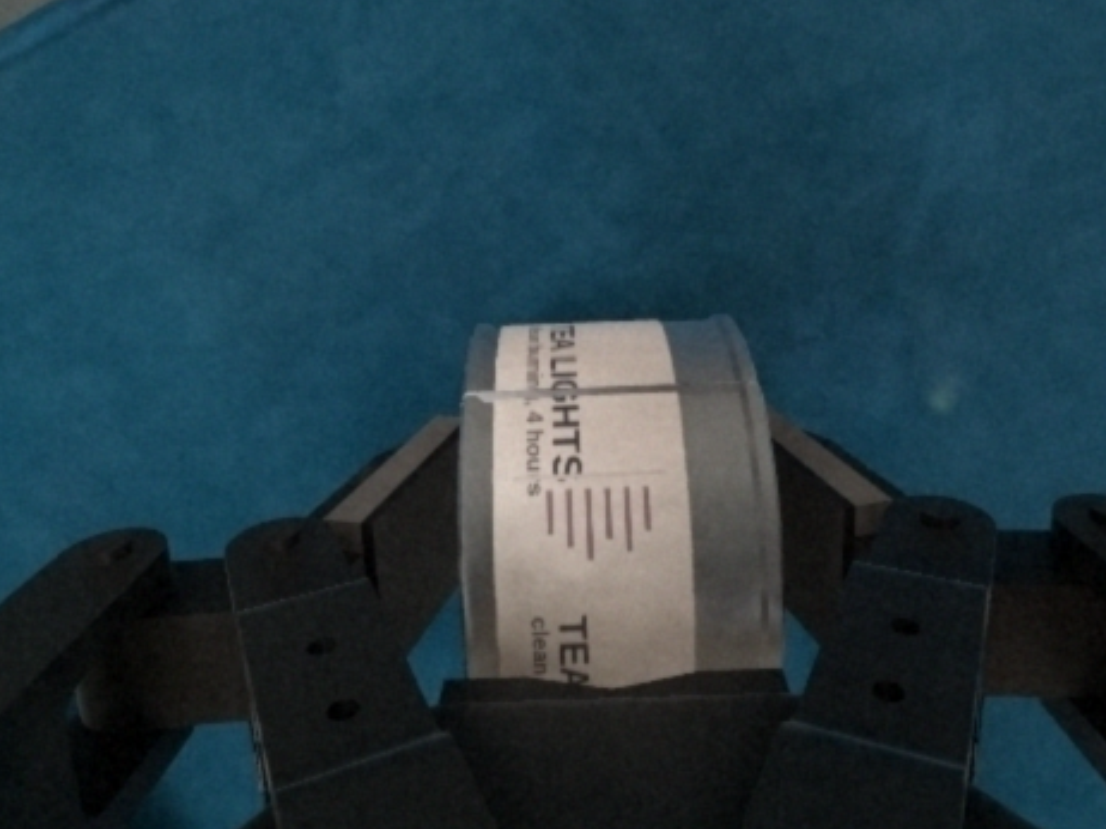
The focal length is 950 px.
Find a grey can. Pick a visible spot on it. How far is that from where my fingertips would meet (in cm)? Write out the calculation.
Where the fingertips would meet: at (603, 467), depth ~ 15.2 cm
Grey can: at (525, 358), depth ~ 12.4 cm
Forward = object depth - fingertip depth = 12.4 - 15.2 = -2.8 cm
Right of the fingertips ~ -1.1 cm
Down from the fingertips ~ -2.0 cm
Total distance = sqrt(forward**2 + right**2 + down**2) = sqrt((-2.8)**2 + (-1.1)**2 + (-2.0)**2) = 3.6 cm
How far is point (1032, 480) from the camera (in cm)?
18.3
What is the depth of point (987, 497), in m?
0.18
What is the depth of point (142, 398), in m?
0.18
